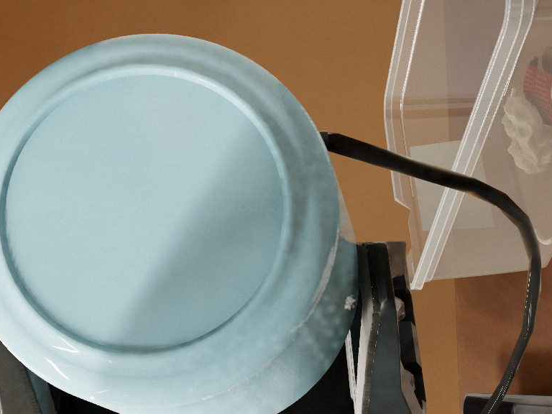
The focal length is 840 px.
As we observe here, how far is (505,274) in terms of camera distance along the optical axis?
0.739 metres

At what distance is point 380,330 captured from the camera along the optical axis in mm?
178

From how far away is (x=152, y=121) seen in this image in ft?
0.405

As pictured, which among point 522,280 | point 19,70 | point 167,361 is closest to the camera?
point 167,361

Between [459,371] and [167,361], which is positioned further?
[459,371]

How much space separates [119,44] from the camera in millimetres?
127

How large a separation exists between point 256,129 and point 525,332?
28.2 cm

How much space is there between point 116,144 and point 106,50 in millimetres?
15

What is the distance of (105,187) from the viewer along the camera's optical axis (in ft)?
0.399

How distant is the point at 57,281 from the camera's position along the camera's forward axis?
0.392 ft

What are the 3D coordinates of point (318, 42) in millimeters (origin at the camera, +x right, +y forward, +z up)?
(46, 914, 179)

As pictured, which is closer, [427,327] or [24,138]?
[24,138]

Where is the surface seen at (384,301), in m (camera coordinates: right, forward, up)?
(0.022, 0.172, -0.019)

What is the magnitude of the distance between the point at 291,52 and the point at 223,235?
2.664ft

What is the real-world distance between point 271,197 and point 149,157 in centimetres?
1.9

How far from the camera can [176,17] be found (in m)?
0.910

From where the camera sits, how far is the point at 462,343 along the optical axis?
89.6cm

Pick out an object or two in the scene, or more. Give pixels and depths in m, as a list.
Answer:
- blue cup [175, 162]: 0.122 m
